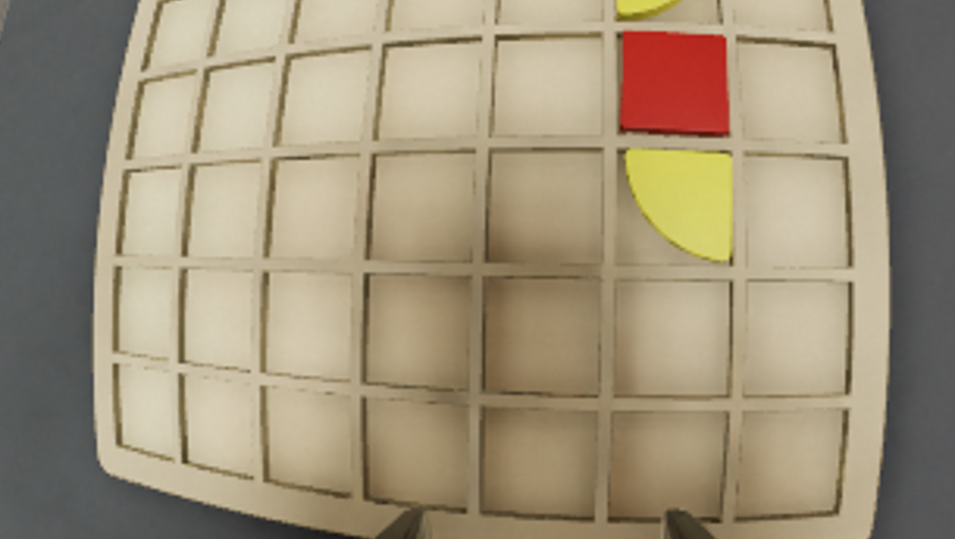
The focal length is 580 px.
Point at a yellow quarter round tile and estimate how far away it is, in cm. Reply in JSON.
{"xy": [677, 195], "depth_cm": 12.7}
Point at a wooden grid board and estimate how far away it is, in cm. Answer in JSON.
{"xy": [280, 245], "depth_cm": 14.2}
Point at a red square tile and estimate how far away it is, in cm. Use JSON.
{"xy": [684, 83], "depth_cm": 12.9}
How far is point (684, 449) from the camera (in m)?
0.127
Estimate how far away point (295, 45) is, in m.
0.143
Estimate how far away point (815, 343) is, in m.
0.125
